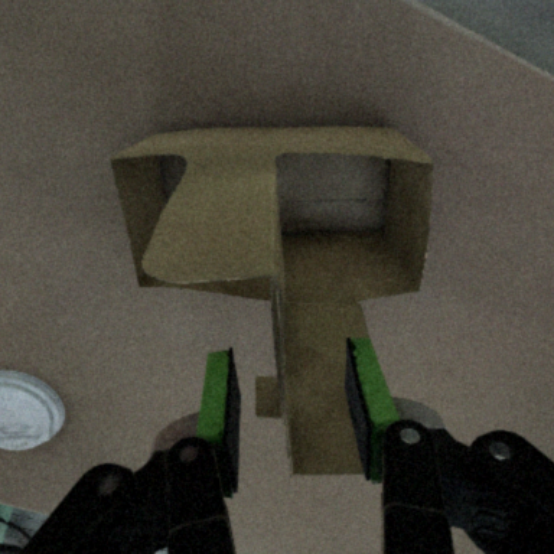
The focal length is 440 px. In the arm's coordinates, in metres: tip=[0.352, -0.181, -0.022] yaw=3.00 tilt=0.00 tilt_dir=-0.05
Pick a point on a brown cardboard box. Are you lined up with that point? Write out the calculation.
Brown cardboard box: pixel (240, 191)
Spot straight below the gripper: (281, 278)
Offset right in the image ≈ -0.014 m
Offset up in the image ≈ 0.046 m
Image right, in the arm's axes = (cos(yaw), sin(yaw)) = (cos(3.00), sin(3.00)) = (-0.990, 0.141)
Image up, in the arm's axes = (-sin(yaw), cos(yaw)) = (-0.141, -0.990)
Move = offset right × image right + offset up × image up = -0.014 × (-0.990, 0.141) + 0.046 × (-0.141, -0.990) = (0.007, -0.048) m
Goal = tip + move = (0.352, -0.181) + (0.007, -0.048) = (0.359, -0.229) m
Distance to move = √(0.007² + (-0.048)²) = 0.049 m
Lined up (within 0.02 m)? 0.049 ≥ 0.02, so no
